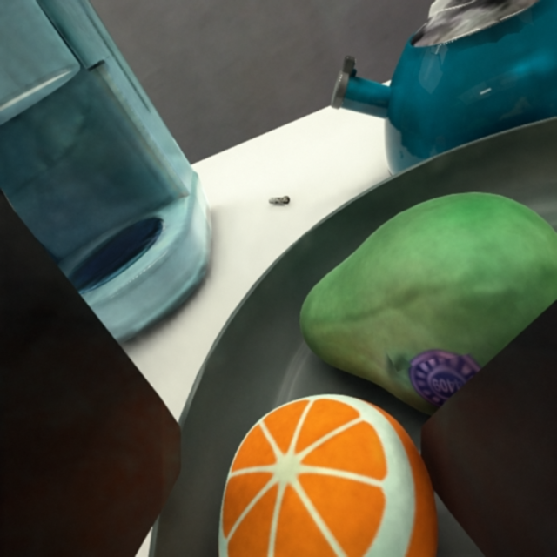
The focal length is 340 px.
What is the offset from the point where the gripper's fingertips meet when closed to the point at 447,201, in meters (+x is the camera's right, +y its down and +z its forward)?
(0.040, -0.063, 0.004)

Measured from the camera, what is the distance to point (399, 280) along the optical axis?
89mm

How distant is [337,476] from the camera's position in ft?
0.237

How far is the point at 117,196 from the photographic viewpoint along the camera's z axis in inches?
11.22

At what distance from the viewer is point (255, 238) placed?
267mm

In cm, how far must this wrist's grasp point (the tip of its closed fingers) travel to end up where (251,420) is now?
4.9

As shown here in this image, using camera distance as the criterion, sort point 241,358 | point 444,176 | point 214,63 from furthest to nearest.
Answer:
1. point 214,63
2. point 444,176
3. point 241,358

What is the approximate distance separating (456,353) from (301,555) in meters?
0.053

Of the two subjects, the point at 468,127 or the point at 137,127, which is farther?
the point at 137,127

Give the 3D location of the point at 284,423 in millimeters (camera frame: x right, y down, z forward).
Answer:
(1, 38, 90)

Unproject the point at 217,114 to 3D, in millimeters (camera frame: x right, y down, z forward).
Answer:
(-168, -449, 940)

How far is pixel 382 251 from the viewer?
9.6 cm

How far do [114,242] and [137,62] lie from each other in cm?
82.2

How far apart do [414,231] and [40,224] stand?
0.982 ft

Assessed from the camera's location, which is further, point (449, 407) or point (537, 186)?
point (537, 186)

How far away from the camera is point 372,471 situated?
7.3cm

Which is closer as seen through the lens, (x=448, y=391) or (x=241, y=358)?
(x=448, y=391)

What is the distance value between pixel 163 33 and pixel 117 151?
0.769 m

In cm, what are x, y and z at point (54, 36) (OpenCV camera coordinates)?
(-11.4, -12.3, 17.4)

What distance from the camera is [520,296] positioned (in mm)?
75

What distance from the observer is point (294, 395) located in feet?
0.461

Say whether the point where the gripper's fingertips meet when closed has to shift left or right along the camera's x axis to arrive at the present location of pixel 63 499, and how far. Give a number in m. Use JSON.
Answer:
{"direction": "left", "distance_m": 0.032}

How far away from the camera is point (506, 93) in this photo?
163mm

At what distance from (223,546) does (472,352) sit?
0.234 ft

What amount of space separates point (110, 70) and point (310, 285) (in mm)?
199

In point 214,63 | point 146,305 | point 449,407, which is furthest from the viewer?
point 214,63

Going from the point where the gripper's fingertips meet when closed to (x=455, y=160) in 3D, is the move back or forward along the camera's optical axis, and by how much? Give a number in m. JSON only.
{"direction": "forward", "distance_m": 0.076}
